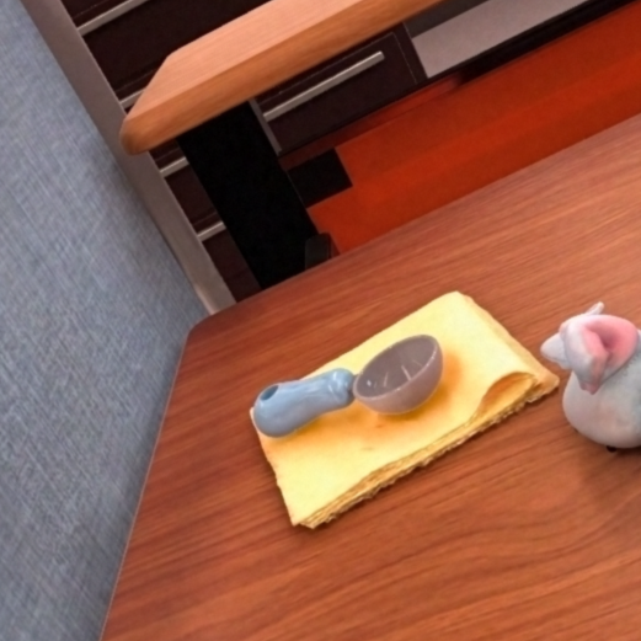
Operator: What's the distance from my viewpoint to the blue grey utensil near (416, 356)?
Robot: Around 38.6 cm.
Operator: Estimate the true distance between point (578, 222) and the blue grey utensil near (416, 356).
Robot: Close to 12.4 cm.
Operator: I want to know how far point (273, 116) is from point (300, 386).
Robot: About 144.9 cm, straight-line.
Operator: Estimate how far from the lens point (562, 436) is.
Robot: That's 32.7 cm.
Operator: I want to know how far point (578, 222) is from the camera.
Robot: Its depth is about 46.0 cm.
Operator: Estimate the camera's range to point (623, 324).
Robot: Its depth is about 28.8 cm.
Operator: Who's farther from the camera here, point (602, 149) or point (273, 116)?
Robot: Point (273, 116) is more distant.
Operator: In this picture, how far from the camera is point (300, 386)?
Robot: About 39.0 cm.
